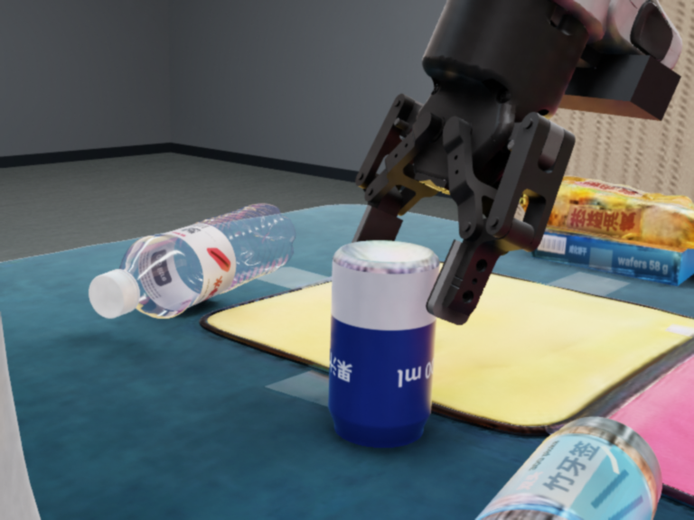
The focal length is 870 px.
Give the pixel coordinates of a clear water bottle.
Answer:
(177,279)

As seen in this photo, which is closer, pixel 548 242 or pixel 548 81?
pixel 548 81

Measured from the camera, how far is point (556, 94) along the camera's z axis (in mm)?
431

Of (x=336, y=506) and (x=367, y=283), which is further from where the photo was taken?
(x=367, y=283)

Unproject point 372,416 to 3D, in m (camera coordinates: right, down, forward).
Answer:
(0.013, 0.080, 0.444)

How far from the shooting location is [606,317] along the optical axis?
0.676m

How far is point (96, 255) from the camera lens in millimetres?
826

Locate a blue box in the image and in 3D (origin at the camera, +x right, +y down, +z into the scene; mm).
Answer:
(558, 246), at (207, -14, 850)

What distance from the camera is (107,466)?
0.424 meters

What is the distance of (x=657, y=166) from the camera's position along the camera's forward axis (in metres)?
1.493

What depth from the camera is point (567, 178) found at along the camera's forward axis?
88.1 centimetres

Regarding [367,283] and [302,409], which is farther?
[302,409]

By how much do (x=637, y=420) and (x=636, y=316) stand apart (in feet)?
0.677

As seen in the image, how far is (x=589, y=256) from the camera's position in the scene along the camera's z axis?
830mm

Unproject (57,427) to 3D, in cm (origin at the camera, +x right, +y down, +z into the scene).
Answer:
(-15.5, 9.0, 46.4)

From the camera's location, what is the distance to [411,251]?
1.522 ft

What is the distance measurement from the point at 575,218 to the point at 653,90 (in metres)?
0.413

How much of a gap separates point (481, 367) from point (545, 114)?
18.9 centimetres

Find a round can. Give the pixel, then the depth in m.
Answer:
[386, 320], 0.431 m

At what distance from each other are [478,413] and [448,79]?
0.187 m
